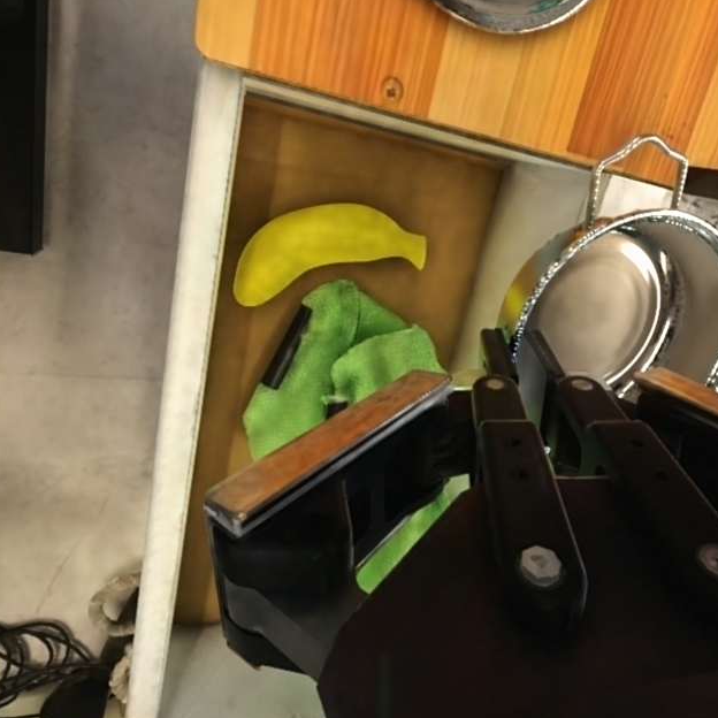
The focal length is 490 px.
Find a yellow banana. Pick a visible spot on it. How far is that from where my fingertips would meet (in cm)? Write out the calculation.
Where the fingertips would meet: at (508, 353), depth ≈ 16.9 cm
Yellow banana: at (361, 239), depth ≈ 24.1 cm
Forward = object depth − fingertip depth = 24.1 − 16.9 = 7.2 cm
Right of the fingertips ≈ -6.0 cm
Down from the fingertips ≈ -4.6 cm
Total distance = √(forward² + right² + down²) = √(7.2² + (-6.0)² + (-4.6)²) = 10.4 cm
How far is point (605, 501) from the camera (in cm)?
8.8
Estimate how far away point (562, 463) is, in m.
0.126
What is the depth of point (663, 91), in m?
0.202
